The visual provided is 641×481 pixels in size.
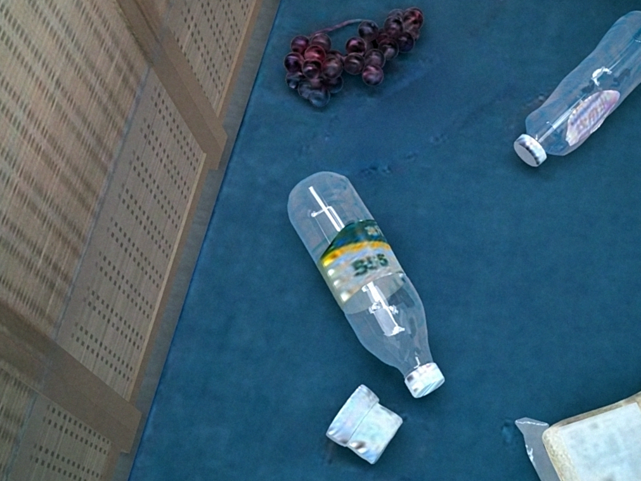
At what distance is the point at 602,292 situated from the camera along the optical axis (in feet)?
3.388

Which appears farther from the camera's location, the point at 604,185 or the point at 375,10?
the point at 375,10

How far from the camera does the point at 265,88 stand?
3.787ft

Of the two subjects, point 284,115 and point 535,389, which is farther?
point 284,115

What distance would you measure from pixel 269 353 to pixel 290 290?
0.212ft

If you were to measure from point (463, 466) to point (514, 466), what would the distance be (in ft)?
0.147

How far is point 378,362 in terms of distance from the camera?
103.8cm

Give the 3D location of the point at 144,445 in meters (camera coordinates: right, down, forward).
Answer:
(-0.163, 0.190, 1.040)

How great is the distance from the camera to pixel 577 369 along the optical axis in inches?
39.80

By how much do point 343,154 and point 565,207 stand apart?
0.731 feet

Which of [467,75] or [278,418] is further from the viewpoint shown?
[467,75]

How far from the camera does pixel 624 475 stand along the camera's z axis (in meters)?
0.933

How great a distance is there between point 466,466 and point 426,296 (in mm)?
162

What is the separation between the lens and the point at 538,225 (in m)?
1.063

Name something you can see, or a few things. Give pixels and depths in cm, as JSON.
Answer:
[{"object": "clear bottle", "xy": [615, 75], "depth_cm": 104.9}, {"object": "white stepped cylinder", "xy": [366, 434], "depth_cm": 96.7}]

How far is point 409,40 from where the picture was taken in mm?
1123

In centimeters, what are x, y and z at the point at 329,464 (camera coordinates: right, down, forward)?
(0.8, 20.1, 101.1)

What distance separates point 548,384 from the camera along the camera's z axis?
1010 mm
